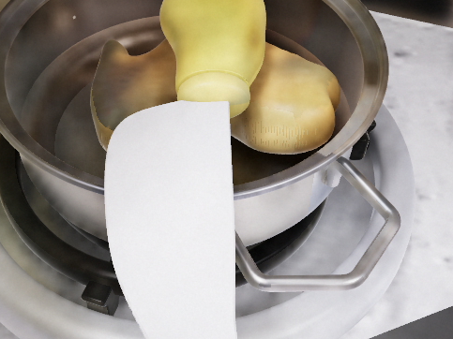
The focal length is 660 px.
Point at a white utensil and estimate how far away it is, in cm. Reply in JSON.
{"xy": [161, 279], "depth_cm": 11.3}
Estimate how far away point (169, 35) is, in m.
0.165
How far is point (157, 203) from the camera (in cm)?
12.6
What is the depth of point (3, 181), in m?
0.173
